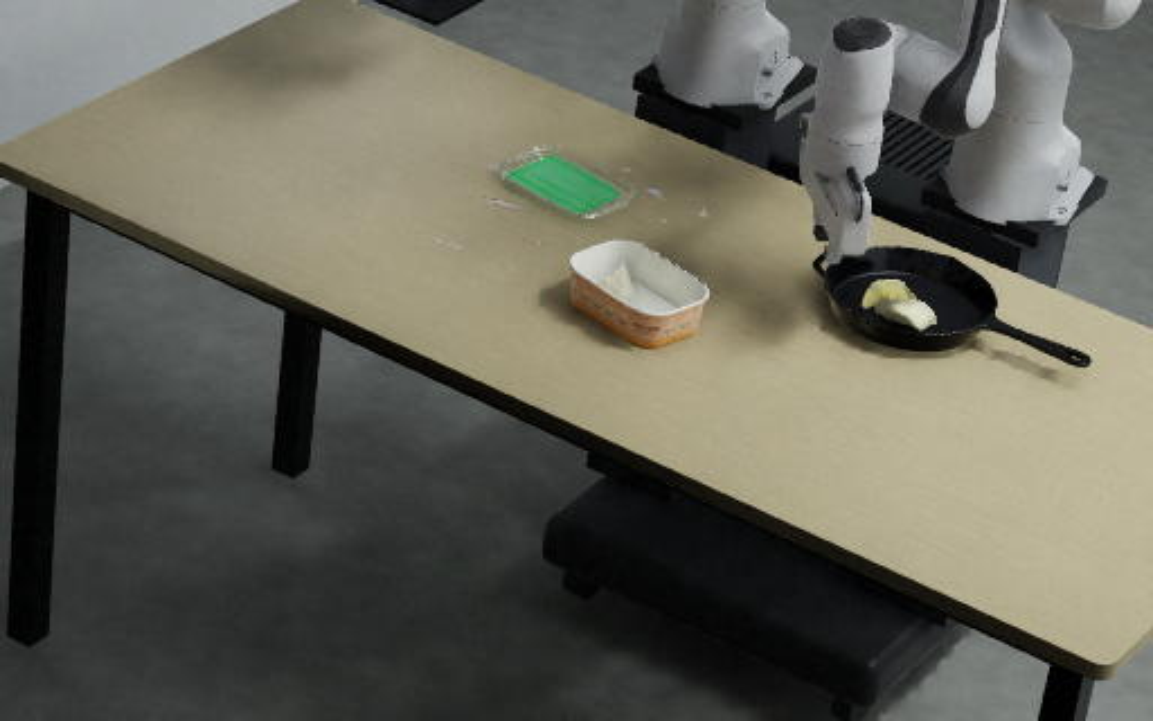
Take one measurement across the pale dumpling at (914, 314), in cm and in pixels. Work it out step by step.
Real span ≈ 7.3 cm
Edges: (880, 302), (936, 322)
Apparent span = sqrt((936 - 880)^2 + (322 - 302)^2) = 59 px
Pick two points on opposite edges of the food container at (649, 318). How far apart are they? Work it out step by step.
Real span ≈ 17.8 cm
Edges: (575, 252), (695, 332)
Apparent span = sqrt((695 - 575)^2 + (332 - 252)^2) = 144 px
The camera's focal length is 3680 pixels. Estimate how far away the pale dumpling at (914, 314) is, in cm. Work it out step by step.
Depth = focal length * real span / apparent span = 3680 * 7.3 / 59 = 455.3 cm
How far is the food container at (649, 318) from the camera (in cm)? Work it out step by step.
Depth = focal length * real span / apparent span = 3680 * 17.8 / 144 = 454.9 cm
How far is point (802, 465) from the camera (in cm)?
419.0
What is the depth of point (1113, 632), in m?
3.973
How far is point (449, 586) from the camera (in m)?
5.206
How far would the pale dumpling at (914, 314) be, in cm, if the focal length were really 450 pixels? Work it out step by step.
Depth = focal length * real span / apparent span = 450 * 7.3 / 59 = 55.7 cm
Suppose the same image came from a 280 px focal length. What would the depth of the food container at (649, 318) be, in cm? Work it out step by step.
Depth = focal length * real span / apparent span = 280 * 17.8 / 144 = 34.6 cm
